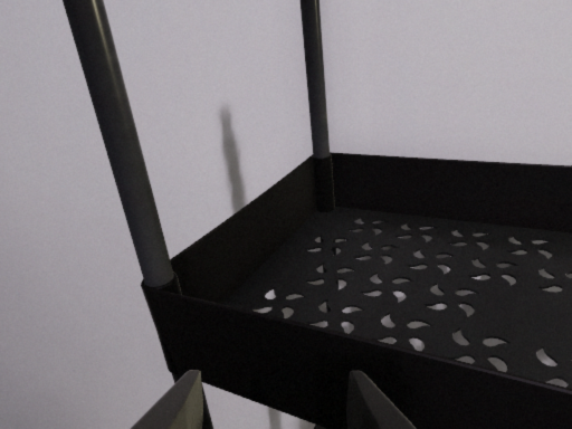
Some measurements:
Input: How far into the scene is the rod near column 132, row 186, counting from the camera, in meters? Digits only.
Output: 0.165
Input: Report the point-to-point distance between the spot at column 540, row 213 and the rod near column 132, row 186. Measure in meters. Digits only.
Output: 0.246
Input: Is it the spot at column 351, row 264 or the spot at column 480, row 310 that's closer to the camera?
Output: spot at column 480, row 310
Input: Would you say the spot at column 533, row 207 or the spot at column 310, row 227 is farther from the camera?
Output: spot at column 310, row 227
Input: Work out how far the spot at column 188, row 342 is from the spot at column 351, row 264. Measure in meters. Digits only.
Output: 0.116
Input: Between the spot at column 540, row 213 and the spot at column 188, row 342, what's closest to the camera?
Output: spot at column 188, row 342
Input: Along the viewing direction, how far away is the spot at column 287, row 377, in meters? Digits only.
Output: 0.166
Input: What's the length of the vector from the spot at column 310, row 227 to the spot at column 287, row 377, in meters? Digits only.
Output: 0.161
